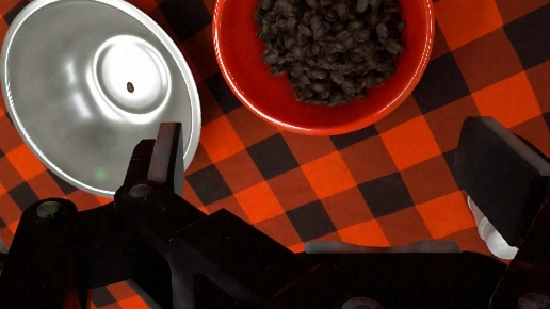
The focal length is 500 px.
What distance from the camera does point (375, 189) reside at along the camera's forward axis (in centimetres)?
49.3

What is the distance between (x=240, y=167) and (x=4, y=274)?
429 millimetres

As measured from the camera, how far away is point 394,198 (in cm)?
49.4

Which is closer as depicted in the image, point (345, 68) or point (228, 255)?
point (228, 255)

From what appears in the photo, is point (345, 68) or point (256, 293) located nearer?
point (256, 293)

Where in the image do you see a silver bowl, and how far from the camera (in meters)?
(66, 42), 0.463 meters

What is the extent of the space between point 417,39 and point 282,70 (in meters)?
0.104

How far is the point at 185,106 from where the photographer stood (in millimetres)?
472

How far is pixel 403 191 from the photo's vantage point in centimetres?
48.8

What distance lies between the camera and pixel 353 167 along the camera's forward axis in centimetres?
48.7

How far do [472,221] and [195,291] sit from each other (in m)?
0.442

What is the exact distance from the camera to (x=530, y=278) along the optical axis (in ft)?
0.268

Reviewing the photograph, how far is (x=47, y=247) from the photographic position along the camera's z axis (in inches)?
3.58

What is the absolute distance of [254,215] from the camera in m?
0.537

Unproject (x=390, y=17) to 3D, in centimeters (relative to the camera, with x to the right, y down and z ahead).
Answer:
(8.4, -10.2, 38.9)

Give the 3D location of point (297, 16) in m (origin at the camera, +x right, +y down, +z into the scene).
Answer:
(0.017, -0.117, 0.430)

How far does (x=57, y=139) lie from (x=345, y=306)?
1.539 ft
